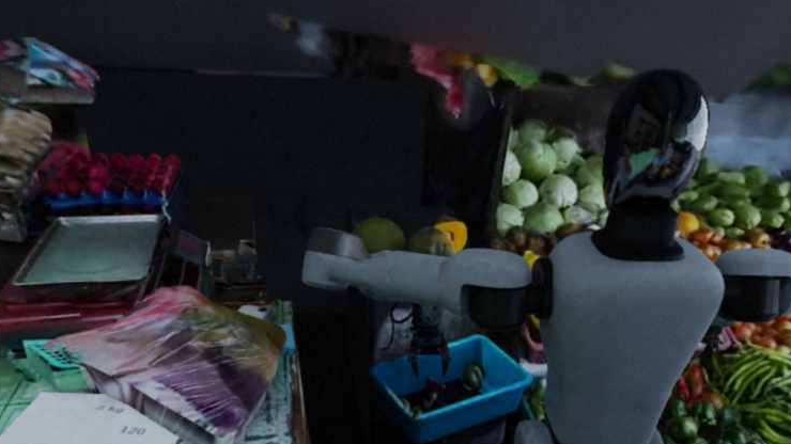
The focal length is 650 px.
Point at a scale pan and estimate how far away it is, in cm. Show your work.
Position in the image: (72, 258)
Edge pixels: (26, 258), (154, 255)
Apparent span = √((154 - 26)² + (258 - 255)²) = 128 px
True span ≈ 24.4 cm
Depth = focal length × true span / apparent span = 650 × 24.4 / 128 = 123.9 cm
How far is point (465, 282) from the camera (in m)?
1.051
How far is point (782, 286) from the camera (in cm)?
109.3
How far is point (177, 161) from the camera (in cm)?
190.8
